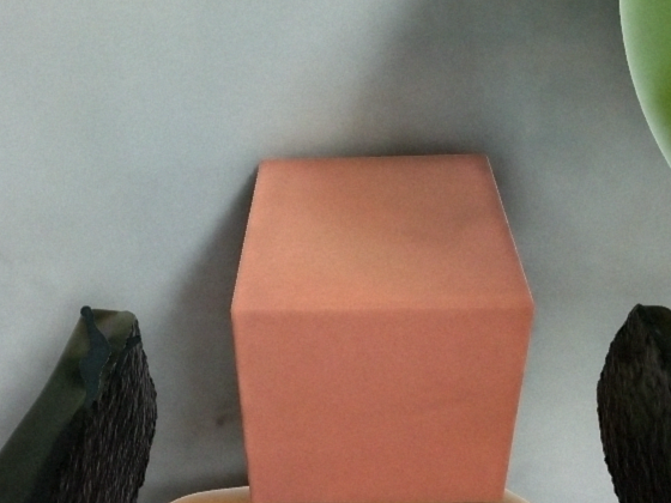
Hey, how wide's the light red cube? Tell me briefly. Approximately 34 mm.
What's the physical length of the light red cube? Tell me briefly. Approximately 48 mm.
distance from camera to the light red cube? Tell me briefly. I'd say 89 mm.
